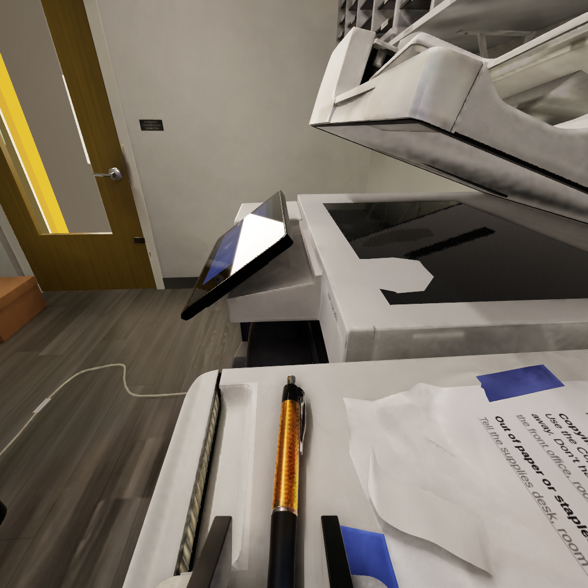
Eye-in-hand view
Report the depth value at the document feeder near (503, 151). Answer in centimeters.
The camera is 18 centimeters from the document feeder near (503, 151).
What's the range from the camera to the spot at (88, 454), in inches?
The camera is 47 inches from the spot at (88, 454).
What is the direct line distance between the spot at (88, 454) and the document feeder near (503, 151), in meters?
My estimate is 1.59 meters.
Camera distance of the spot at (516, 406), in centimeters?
Depth: 19 centimeters.
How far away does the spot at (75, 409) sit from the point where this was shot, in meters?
It's 1.39 meters away.
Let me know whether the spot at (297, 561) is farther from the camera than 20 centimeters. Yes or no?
no
